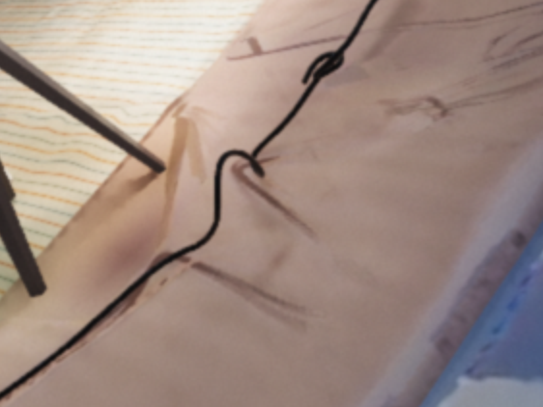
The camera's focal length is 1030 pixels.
From where this photo was taken, how far away is the spot at pixel (x=68, y=108) in mm? Just the number.
Answer: 567
Need to know if the spot at pixel (x=217, y=215) is further from the camera than the spot at pixel (x=82, y=110).
Answer: No
What's the distance to the spot at pixel (x=29, y=271) from the camera position in mm? Just the number.
Answer: 560
More than 400 mm between the camera and the spot at pixel (x=55, y=97)?
Answer: Yes
